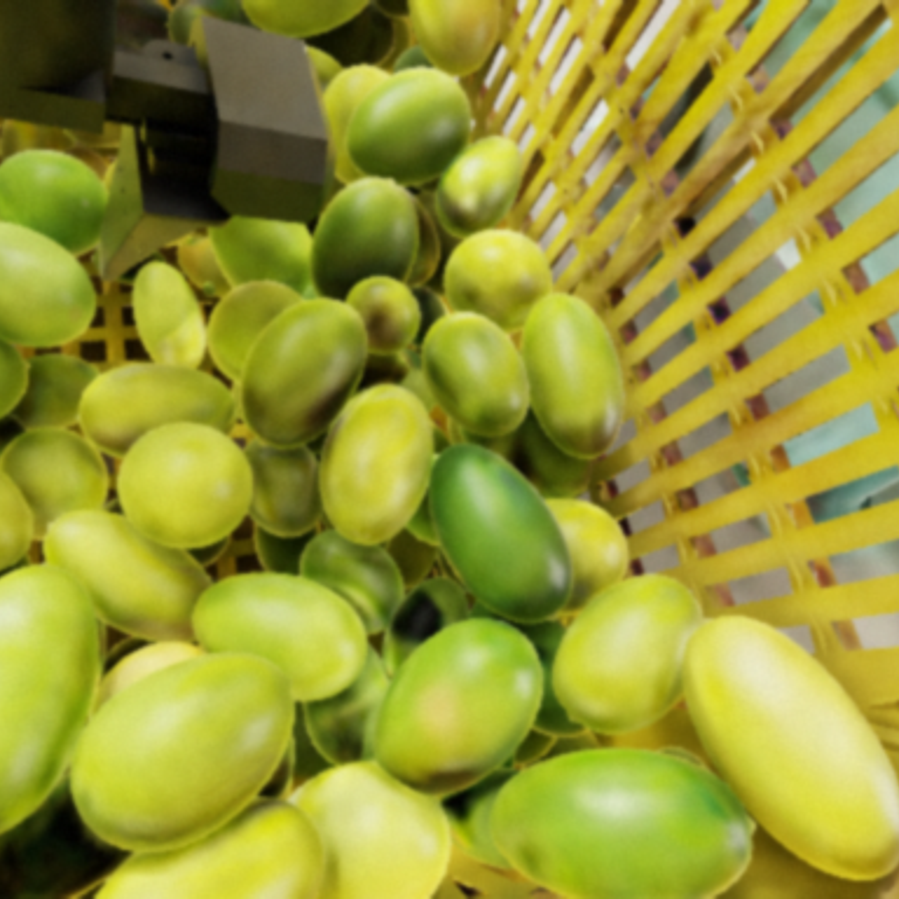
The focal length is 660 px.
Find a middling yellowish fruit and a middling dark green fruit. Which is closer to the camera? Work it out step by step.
Middling yellowish fruit: pixel (762, 736), depth ≈ 15.3 cm
Middling dark green fruit: pixel (481, 537), depth ≈ 20.1 cm
Comparison: 15.3 < 20.1
Closer: middling yellowish fruit
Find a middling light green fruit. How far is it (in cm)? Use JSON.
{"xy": [38, 687], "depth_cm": 16.1}
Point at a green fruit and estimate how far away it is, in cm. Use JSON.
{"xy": [31, 291], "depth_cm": 23.1}
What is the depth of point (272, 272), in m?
0.280
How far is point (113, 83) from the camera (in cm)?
18.7
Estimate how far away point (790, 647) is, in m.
0.164
